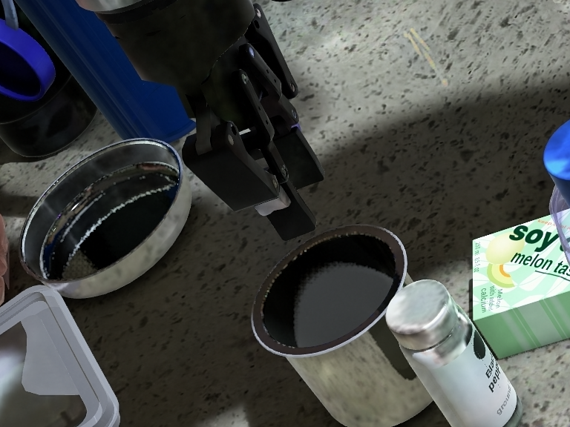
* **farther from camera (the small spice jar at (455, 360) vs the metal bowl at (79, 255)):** metal bowl
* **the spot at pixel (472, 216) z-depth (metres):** 1.38
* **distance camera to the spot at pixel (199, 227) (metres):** 1.51
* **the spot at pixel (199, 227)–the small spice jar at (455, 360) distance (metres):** 0.36
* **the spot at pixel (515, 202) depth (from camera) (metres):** 1.37
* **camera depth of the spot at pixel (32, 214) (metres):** 1.57
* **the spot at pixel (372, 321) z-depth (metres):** 1.23
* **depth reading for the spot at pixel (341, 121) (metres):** 1.52
